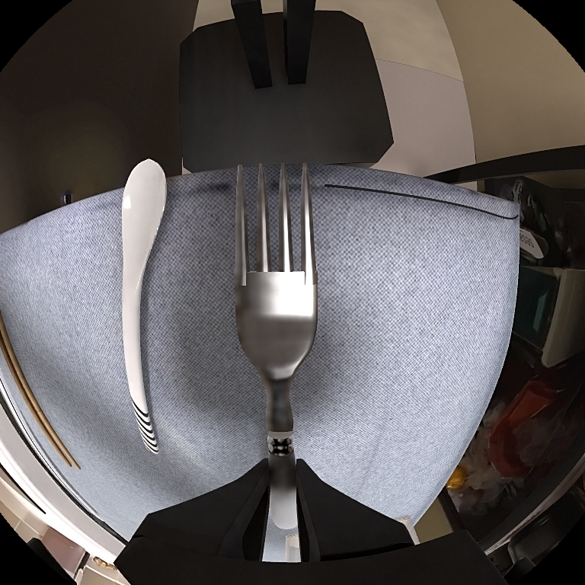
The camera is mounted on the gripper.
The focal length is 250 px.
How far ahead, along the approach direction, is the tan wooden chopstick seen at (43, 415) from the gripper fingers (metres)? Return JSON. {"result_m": 0.043}
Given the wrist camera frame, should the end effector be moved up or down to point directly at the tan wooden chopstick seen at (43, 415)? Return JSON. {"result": "down"}
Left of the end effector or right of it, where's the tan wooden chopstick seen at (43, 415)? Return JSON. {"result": "left"}
